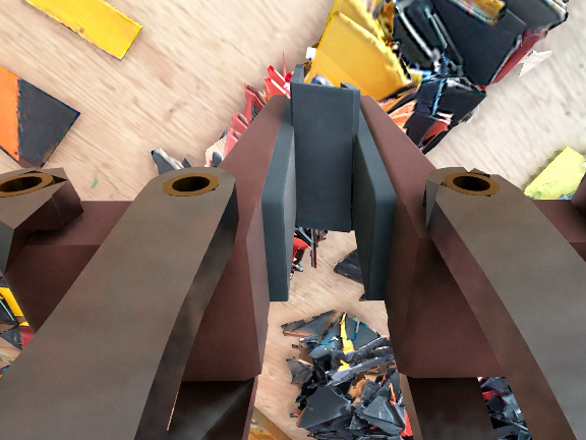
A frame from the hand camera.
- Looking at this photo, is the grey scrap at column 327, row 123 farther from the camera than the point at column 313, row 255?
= No.
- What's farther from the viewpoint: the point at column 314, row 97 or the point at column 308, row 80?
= point at column 308, row 80
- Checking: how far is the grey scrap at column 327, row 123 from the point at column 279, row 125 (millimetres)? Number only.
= 10
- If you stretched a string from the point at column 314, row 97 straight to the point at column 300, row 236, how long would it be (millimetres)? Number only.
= 130
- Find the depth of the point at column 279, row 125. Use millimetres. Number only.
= 80
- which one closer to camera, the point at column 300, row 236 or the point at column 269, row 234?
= point at column 269, row 234
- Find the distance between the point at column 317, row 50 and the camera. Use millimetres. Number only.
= 166
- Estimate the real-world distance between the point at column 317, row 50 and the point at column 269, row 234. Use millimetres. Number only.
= 135
